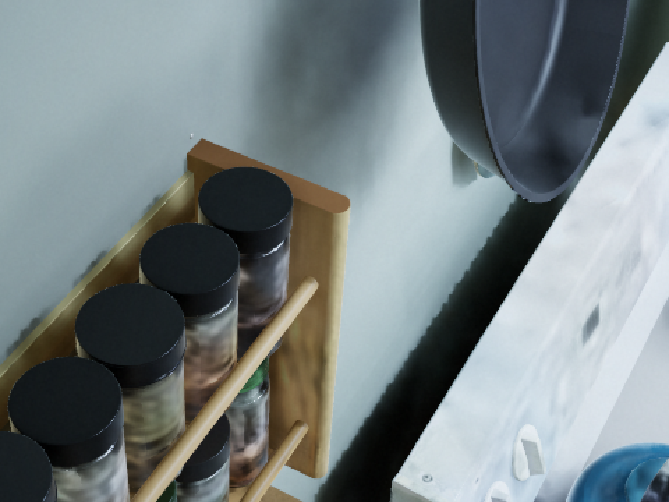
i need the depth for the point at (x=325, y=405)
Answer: 76.9 cm
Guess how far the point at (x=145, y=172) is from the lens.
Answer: 64.7 cm
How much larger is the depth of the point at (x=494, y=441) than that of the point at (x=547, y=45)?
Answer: 29.0 cm
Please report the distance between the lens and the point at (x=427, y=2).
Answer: 68.0 cm
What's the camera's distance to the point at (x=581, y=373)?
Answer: 132.6 cm
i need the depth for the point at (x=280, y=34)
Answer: 73.2 cm
